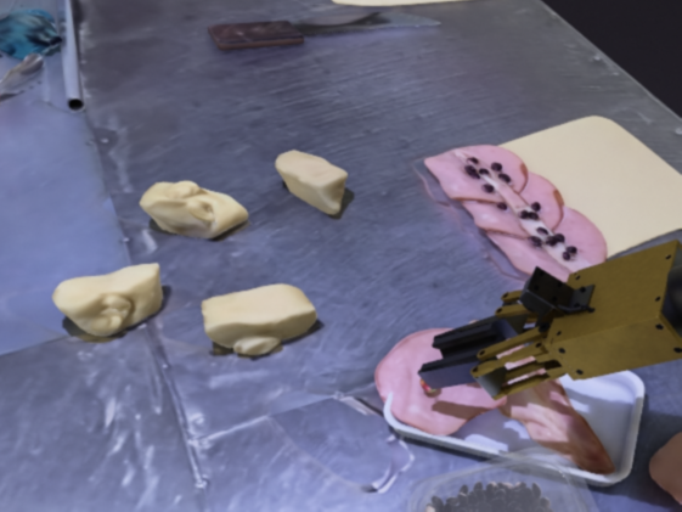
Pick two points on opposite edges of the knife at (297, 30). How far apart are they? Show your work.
Real size ≈ 33.8 cm
Edges: (211, 38), (433, 20)
Size in the image = sqrt((433 - 211)^2 + (38 - 20)^2) = 223 px
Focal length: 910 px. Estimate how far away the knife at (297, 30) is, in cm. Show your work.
Distance from the camera = focal length * real size / size in the image = 910 * 33.8 / 223 = 137.9 cm
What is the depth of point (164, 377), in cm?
90.5
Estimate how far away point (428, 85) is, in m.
1.26
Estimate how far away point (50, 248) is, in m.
1.07
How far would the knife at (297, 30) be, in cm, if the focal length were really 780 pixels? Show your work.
Distance from the camera = focal length * real size / size in the image = 780 * 33.8 / 223 = 118.2 cm
